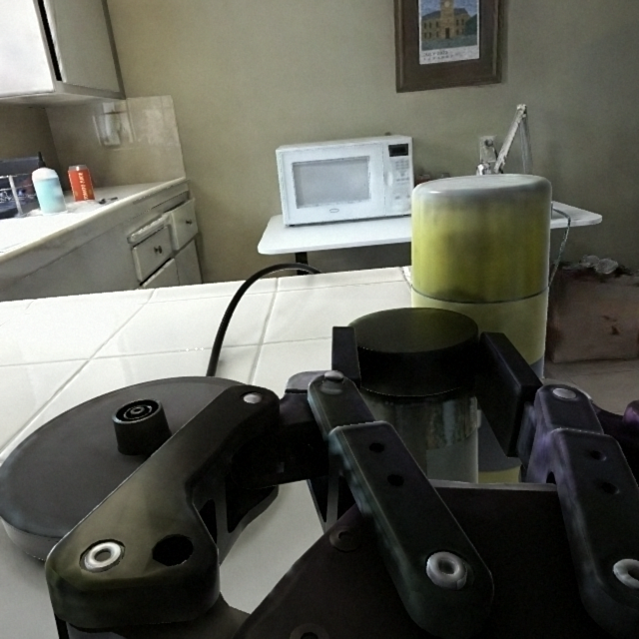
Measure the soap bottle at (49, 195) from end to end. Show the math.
Actual size ≈ 13.4 cm
Endpoints: (42, 167), (55, 214)
Size in the image = √((55 - 42)² + (214 - 167)²) = 49 px
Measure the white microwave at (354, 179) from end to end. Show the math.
Actual size ≈ 53.5 cm
Endpoints: (279, 186), (414, 174)
Size in the image = √((414 - 279)² + (186 - 174)²) = 136 px
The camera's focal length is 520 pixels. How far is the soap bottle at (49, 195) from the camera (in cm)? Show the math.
Depth = focal length · actual size / size in the image = 520 · 13.4 / 49 = 142.2 cm
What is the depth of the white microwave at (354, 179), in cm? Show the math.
Depth = focal length · actual size / size in the image = 520 · 53.5 / 136 = 204.6 cm
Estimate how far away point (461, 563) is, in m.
0.070
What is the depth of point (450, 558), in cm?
7.0
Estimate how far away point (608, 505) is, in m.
0.082
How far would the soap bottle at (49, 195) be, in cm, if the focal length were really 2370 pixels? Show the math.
Depth = focal length · actual size / size in the image = 2370 · 13.4 / 49 = 648.1 cm
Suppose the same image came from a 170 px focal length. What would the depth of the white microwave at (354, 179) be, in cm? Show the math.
Depth = focal length · actual size / size in the image = 170 · 53.5 / 136 = 66.9 cm
